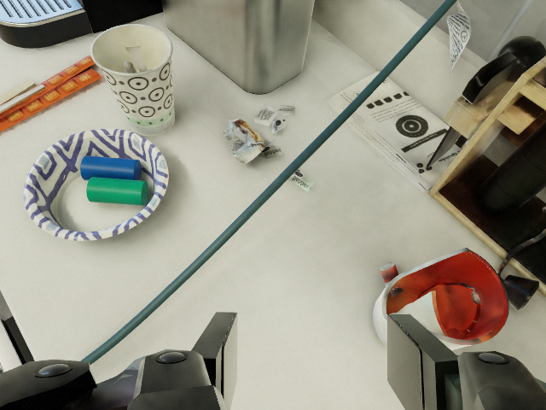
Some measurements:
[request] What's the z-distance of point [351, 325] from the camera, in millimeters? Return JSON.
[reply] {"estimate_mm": 404}
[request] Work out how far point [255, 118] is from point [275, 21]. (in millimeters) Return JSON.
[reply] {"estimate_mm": 129}
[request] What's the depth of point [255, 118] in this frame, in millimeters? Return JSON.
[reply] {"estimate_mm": 543}
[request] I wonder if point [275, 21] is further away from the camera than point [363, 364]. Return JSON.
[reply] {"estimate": true}
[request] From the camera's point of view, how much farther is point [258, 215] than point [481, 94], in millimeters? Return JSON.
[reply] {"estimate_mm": 78}
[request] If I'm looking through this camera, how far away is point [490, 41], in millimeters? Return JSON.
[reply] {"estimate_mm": 477}
